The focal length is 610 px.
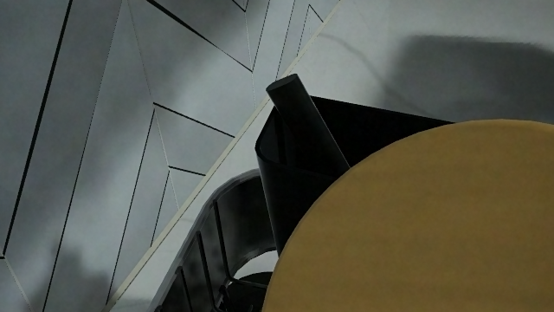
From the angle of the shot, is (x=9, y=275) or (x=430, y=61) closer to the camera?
(x=9, y=275)

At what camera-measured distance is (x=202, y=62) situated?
1.560 feet

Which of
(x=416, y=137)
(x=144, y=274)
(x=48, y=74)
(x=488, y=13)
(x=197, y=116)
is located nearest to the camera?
(x=416, y=137)

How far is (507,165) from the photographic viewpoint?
0.138 meters

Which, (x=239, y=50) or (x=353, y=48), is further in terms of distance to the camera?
(x=353, y=48)

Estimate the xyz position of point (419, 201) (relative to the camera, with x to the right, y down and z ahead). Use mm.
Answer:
(35, 11, 148)

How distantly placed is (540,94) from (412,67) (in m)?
0.128

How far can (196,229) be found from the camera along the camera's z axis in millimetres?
296

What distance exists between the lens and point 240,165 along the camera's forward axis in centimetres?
53.2

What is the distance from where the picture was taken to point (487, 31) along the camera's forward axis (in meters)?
0.683

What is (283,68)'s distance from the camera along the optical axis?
2.086 ft

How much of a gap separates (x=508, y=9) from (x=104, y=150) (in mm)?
539

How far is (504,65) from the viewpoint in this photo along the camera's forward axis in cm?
62.6

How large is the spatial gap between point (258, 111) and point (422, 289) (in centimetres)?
46.3

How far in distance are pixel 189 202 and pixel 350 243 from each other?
35.5 cm

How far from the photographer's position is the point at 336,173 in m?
0.280

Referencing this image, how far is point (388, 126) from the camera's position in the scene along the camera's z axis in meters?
0.279

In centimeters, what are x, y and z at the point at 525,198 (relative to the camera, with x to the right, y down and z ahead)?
(5.4, 0.9, 13.2)

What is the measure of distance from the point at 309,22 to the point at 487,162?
560mm

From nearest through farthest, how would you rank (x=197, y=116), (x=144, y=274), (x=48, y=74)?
(x=48, y=74) → (x=144, y=274) → (x=197, y=116)

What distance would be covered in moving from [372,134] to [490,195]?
0.148 m

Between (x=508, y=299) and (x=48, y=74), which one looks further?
(x=48, y=74)

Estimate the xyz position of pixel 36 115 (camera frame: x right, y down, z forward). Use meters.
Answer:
(-0.128, -0.021, 0.324)
